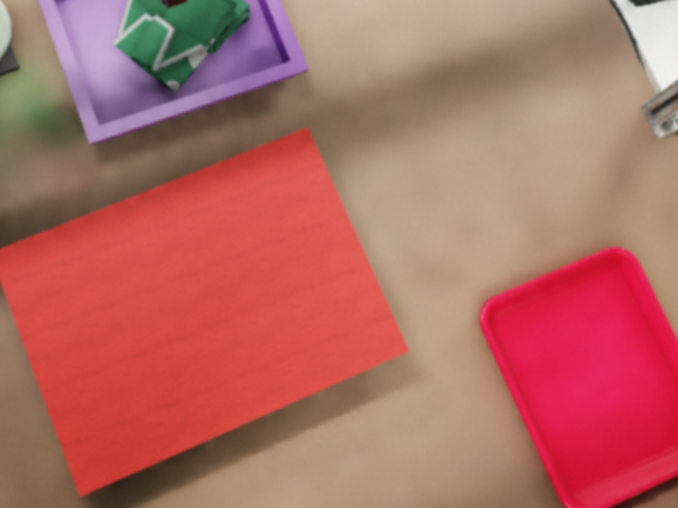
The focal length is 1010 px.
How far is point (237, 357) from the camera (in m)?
1.42
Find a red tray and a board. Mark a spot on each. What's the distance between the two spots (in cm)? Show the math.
Red tray: pixel (620, 387), depth ≈ 152.0 cm
Board: pixel (242, 258), depth ≈ 145.8 cm
Gap in the image plane ≈ 60.1 cm
Depth gap = 152.0 − 145.8 = 6.2 cm
Straight-line distance = √(gap in the image plane² + depth gap²) = √(60.1² + 6.2²) = 60.4 cm
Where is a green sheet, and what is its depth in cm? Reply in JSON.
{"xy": [173, 39], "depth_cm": 157.0}
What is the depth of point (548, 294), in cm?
154.4
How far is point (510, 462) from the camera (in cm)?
148.4
